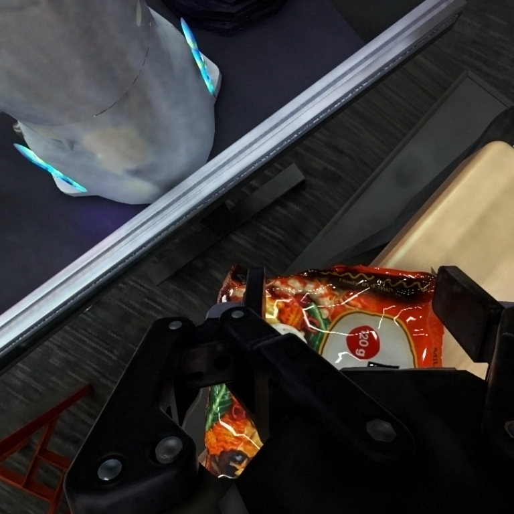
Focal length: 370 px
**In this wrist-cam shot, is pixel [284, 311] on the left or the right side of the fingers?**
Left, as far as I can tell.

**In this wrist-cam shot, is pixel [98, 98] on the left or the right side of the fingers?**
Left, as far as I can tell.

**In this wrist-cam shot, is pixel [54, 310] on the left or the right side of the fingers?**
Left, as far as I can tell.

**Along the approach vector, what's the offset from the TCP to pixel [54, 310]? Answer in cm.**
About 13.2 centimetres.

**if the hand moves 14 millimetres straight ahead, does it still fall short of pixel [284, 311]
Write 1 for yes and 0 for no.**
1

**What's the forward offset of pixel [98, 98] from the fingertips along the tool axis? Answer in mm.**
Around 63 millimetres forward.

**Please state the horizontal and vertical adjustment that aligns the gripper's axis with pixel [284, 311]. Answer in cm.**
It's 2.5 centimetres left and 3.7 centimetres down in the gripper's frame.

